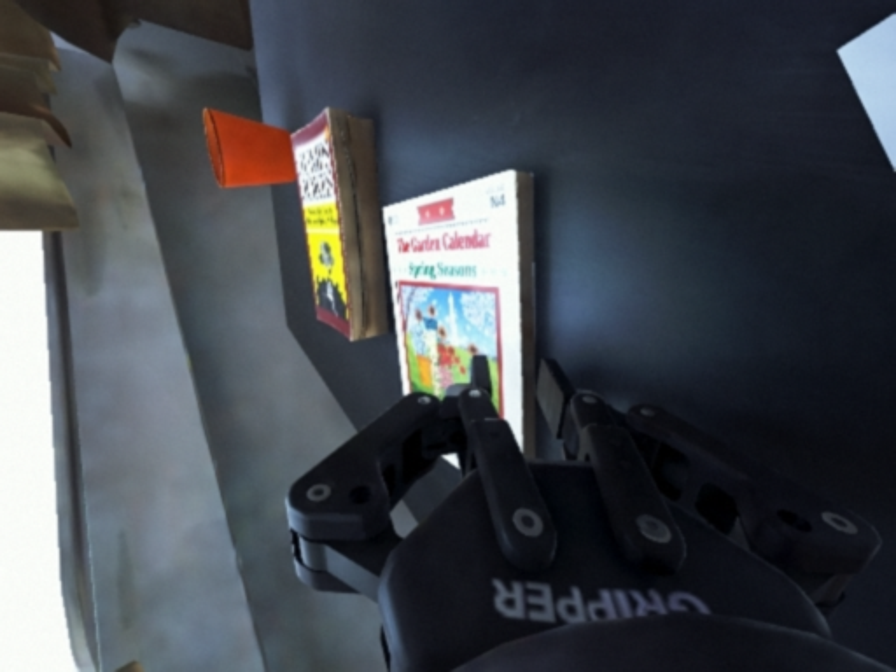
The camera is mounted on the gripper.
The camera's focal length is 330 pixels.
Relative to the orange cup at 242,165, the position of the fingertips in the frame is lower.
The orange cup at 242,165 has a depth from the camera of 0.36 m.
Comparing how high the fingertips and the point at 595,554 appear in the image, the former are higher.
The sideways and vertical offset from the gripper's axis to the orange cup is 0.26 m to the left and 0.12 m up.
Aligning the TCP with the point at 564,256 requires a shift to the right.
